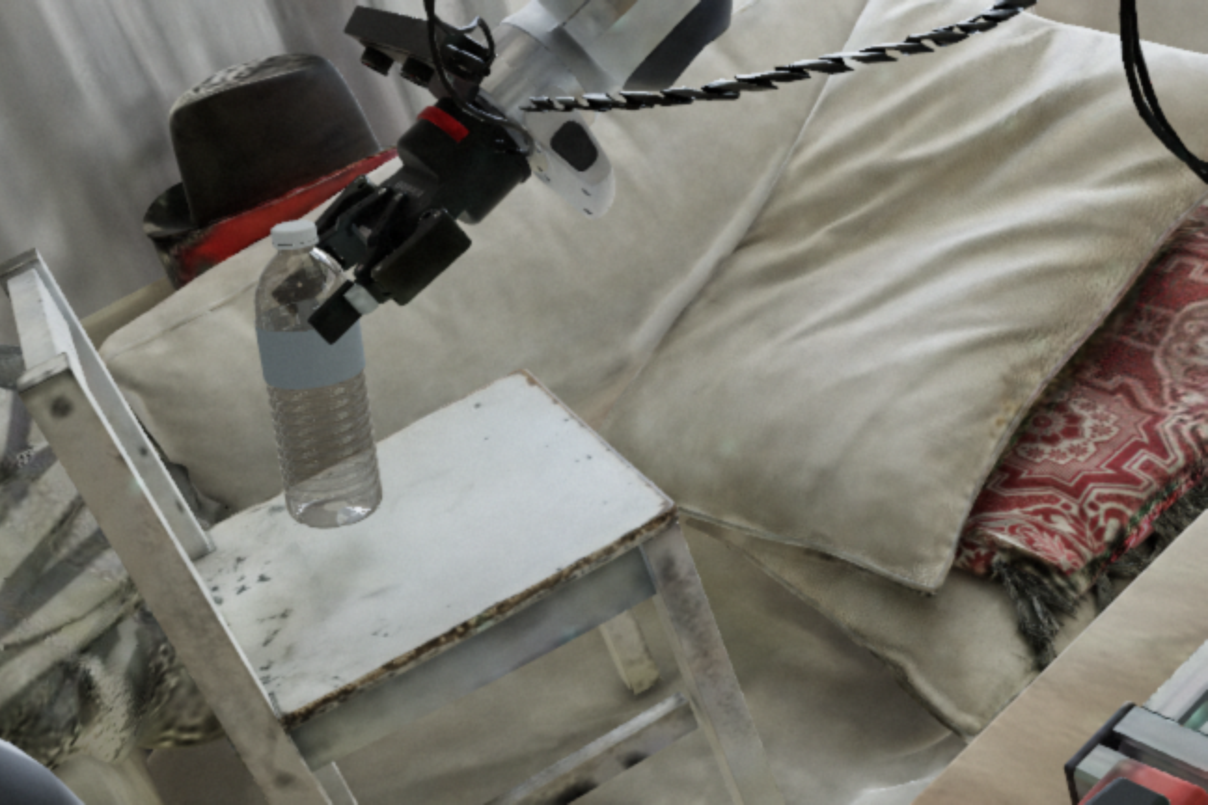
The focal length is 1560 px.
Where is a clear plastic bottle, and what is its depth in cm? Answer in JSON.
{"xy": [330, 487], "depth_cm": 99.2}
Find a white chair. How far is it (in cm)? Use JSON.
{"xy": [511, 483], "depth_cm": 102.9}
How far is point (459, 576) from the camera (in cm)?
95.3
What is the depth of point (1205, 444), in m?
1.104
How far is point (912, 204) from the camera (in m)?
1.268
